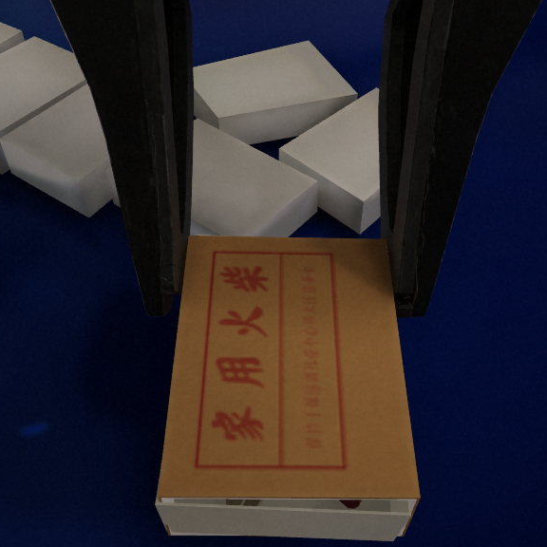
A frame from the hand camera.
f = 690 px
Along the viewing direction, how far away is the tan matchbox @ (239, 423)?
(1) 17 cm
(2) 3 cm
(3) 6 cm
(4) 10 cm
(4) 10 cm
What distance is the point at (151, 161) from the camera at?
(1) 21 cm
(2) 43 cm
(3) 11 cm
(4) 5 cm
(3) 11 cm
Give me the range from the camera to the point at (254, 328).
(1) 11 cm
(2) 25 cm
(1) 11 cm
